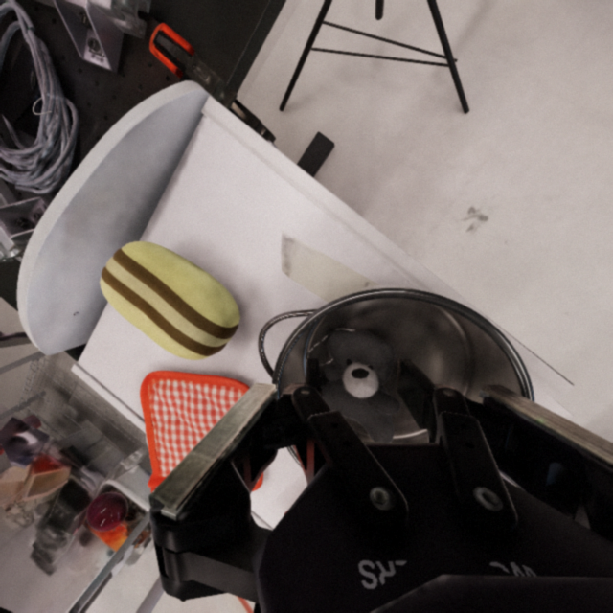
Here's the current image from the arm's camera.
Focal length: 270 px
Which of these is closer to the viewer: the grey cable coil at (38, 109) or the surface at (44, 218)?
the surface at (44, 218)
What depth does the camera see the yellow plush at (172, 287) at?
15.6cm
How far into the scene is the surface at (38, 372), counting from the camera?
143.8cm
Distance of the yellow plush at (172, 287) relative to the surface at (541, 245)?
107.9cm
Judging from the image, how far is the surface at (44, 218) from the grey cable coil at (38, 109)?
27.4cm
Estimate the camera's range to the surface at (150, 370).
22.9cm
